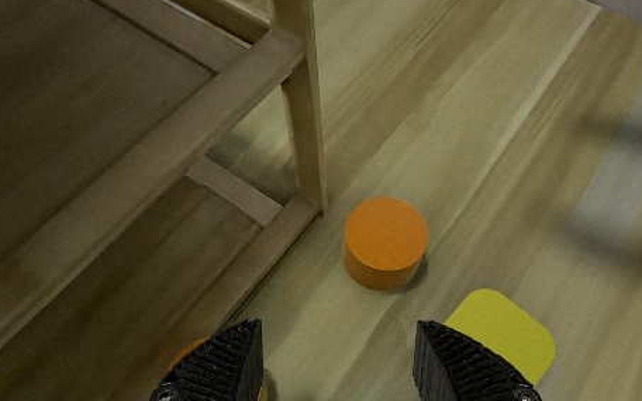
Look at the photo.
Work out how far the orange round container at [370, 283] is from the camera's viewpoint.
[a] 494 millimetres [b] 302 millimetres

b

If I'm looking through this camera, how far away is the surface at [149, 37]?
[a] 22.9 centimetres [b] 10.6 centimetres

a

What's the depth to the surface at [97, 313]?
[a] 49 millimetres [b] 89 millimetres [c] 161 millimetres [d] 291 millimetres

d

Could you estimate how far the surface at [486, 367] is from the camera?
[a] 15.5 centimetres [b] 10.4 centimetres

a

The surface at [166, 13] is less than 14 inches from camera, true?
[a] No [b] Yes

b

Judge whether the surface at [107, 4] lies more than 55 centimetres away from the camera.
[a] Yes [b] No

b

